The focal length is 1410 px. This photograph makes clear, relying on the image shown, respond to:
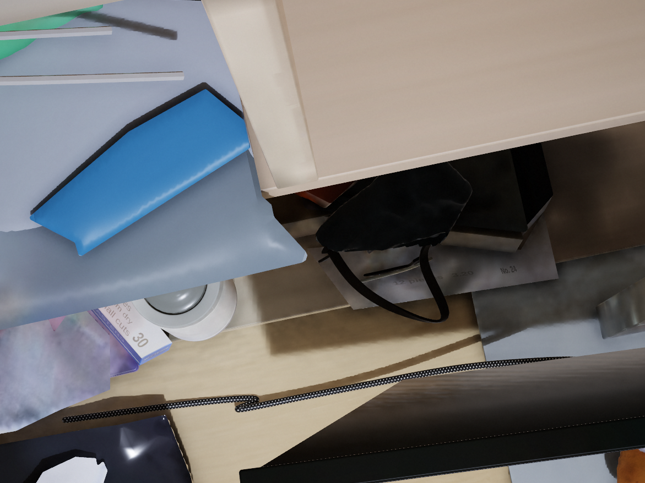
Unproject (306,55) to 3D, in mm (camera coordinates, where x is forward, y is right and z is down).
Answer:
(603, -7, -80)

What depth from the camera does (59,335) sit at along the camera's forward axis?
1.057m

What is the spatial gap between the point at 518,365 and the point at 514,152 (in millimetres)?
417

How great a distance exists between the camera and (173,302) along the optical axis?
37.36 inches

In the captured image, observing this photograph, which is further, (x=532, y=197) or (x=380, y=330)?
(x=380, y=330)

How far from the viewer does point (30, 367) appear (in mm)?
1050

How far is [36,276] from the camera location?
23.25 inches

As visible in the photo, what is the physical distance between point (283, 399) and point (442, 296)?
0.146 meters

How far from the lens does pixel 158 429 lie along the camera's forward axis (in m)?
1.040

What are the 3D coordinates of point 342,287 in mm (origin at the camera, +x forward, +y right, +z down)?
(1061, 15, 35)

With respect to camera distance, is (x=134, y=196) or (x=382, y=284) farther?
(x=382, y=284)

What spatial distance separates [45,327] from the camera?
105.9 cm

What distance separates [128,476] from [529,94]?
55.0cm

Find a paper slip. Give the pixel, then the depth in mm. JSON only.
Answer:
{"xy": [534, 267], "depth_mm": 1057}

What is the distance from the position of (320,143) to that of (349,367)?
49.2 centimetres

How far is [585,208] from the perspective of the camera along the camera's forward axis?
3.490ft

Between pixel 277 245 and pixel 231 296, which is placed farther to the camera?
pixel 231 296

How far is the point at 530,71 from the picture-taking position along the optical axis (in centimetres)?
59.8
